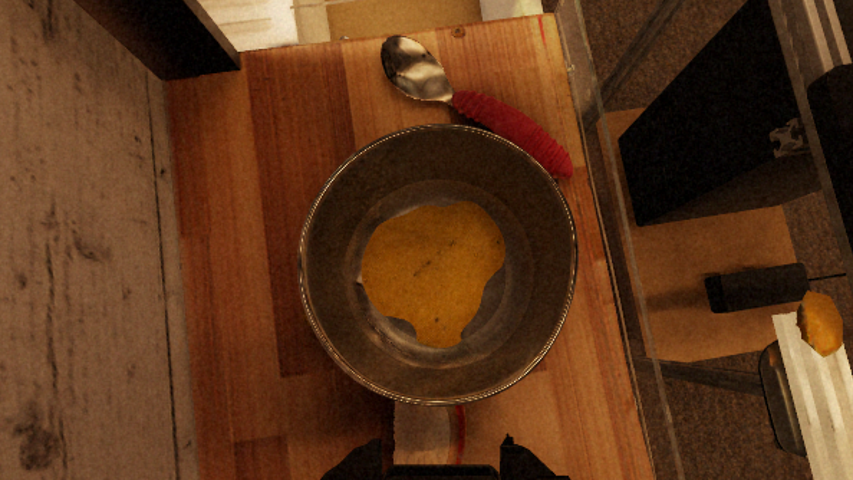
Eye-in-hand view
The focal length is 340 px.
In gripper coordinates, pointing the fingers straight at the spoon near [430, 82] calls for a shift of 0.8 cm left and 19.2 cm up.
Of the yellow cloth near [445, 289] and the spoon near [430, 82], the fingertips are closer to the yellow cloth.
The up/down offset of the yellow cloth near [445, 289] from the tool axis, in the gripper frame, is 6.8 cm up.
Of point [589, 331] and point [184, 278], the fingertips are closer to point [589, 331].
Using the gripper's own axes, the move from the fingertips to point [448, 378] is 0.3 cm right, 3.0 cm up and 1.4 cm forward.
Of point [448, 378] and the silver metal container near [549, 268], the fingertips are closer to point [448, 378].
